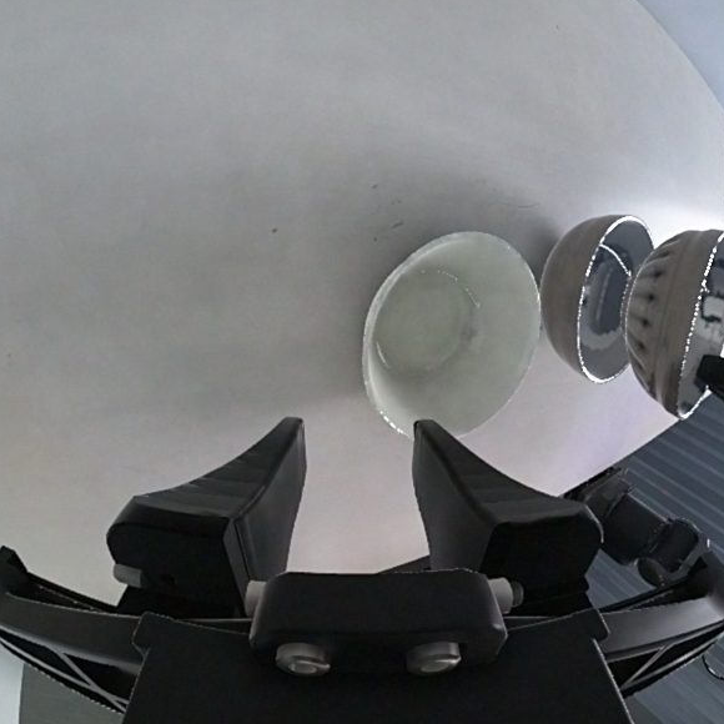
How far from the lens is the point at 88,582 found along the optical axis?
222mm

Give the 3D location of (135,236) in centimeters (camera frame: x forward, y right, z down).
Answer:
(16.9, -12.2, -6.7)

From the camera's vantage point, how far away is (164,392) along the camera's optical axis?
8.08 inches

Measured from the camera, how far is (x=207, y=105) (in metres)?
0.158

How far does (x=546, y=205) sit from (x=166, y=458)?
347 mm

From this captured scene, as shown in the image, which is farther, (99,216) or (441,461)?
(99,216)

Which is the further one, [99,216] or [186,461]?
[186,461]

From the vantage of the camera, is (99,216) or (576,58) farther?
(576,58)

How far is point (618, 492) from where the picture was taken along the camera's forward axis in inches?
18.22

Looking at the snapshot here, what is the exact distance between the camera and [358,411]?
0.870ft

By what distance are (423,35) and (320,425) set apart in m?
0.281

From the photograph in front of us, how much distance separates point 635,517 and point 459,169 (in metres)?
0.524

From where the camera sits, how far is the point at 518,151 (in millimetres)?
241

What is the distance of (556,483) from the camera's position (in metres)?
0.436

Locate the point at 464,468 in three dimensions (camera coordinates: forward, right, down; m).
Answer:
(0.080, 0.023, 0.024)

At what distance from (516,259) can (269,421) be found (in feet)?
0.617

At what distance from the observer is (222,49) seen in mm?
146
